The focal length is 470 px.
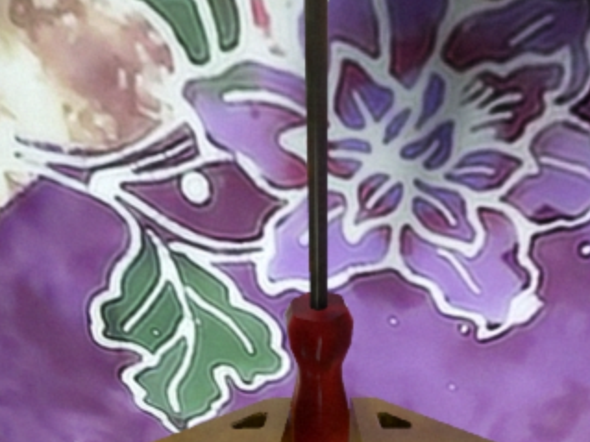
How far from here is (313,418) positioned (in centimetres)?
7.7

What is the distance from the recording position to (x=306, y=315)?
0.071 metres

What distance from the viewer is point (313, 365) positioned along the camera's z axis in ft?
0.240

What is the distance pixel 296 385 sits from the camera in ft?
0.261

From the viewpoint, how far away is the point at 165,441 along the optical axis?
7.2 centimetres

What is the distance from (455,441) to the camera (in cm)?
6.7

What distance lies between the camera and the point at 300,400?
0.254ft
